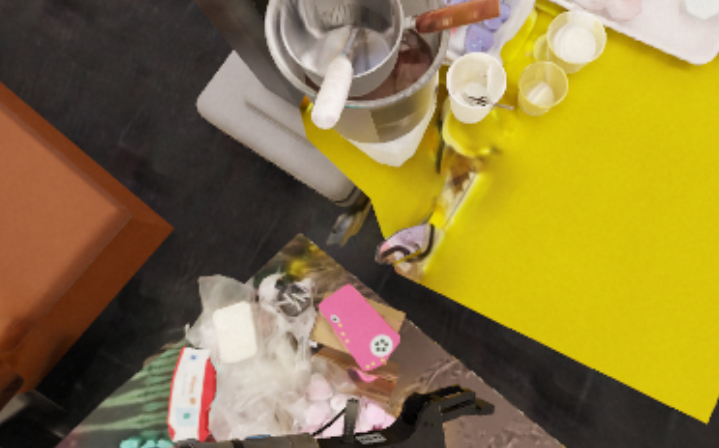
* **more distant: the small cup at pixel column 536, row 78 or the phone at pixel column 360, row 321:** The phone
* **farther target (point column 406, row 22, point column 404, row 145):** Point column 404, row 145
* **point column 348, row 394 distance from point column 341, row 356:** 87 millimeters
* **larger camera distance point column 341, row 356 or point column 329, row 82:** Point column 341, row 356
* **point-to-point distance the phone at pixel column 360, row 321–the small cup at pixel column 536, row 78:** 485 millimeters
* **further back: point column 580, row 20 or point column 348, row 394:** Point column 348, row 394
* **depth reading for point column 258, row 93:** 1165 millimeters
